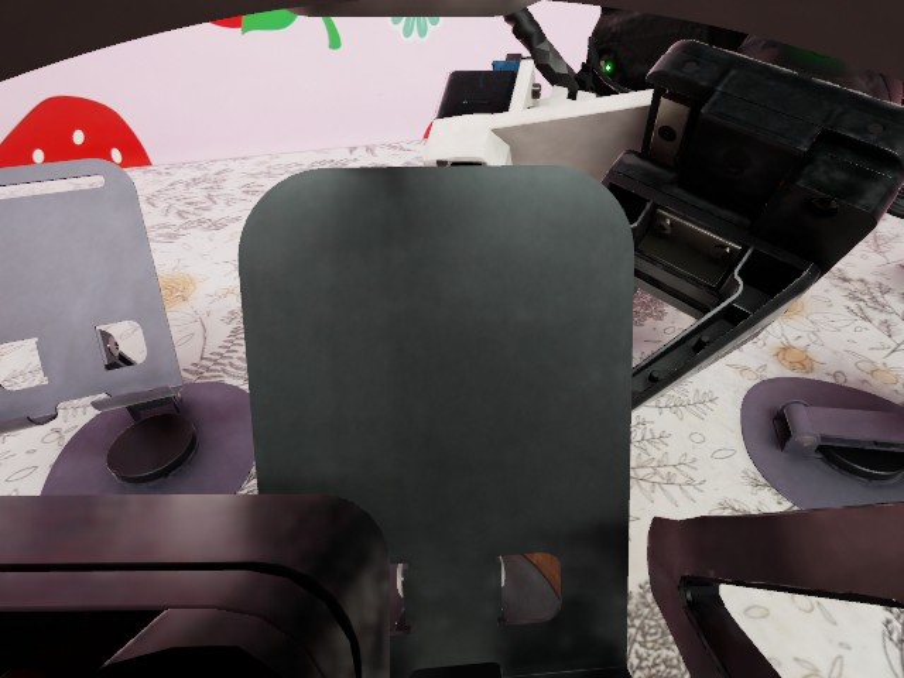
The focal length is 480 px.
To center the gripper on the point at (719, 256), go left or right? Right, as far as I can tell.
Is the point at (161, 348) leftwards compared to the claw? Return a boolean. True
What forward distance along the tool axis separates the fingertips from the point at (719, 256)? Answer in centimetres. About 4.2 cm along the axis.
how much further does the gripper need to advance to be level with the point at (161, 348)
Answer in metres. I'd say 0.061 m.
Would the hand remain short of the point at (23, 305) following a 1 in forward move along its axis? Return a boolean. True
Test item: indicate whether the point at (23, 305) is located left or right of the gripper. The point at (23, 305)? left.
